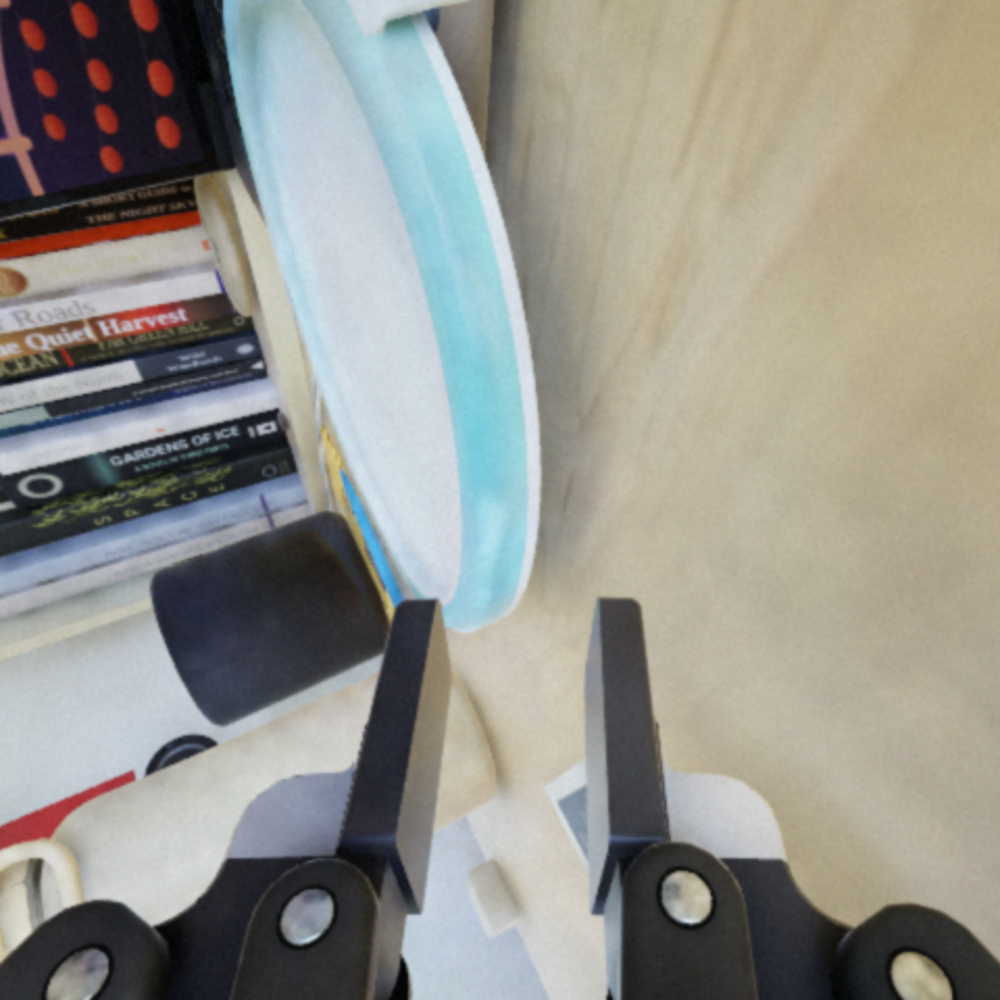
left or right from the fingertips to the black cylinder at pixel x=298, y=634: left
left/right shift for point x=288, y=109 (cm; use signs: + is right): -6
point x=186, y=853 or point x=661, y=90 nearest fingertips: point x=661, y=90
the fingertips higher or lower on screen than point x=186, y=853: higher
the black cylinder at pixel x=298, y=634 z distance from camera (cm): 49
